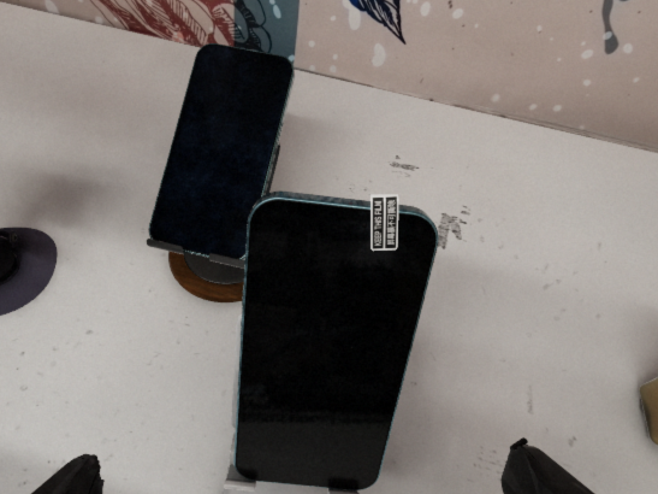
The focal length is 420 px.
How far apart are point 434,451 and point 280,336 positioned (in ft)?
0.536

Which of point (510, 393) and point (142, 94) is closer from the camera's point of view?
point (510, 393)

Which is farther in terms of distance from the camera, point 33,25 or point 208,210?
point 33,25

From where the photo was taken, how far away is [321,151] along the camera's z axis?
0.444 metres

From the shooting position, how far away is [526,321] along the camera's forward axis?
0.346 metres

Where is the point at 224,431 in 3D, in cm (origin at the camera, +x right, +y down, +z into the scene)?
(-6.6, 11.6, 26.2)

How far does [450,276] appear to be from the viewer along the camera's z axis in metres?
0.364

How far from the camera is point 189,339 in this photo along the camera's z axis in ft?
0.969

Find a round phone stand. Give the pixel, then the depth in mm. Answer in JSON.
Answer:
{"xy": [227, 271], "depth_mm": 324}

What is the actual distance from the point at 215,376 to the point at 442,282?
197mm

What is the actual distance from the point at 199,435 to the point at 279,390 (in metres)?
0.109

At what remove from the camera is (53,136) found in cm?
40.3

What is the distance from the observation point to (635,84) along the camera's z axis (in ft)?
1.694

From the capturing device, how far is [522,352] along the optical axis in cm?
32.8

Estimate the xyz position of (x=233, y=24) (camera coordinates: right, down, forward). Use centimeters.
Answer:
(-12.9, -30.0, 55.8)

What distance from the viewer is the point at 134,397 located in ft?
0.873

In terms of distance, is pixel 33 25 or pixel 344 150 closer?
pixel 344 150

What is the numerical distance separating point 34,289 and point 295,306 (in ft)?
0.798
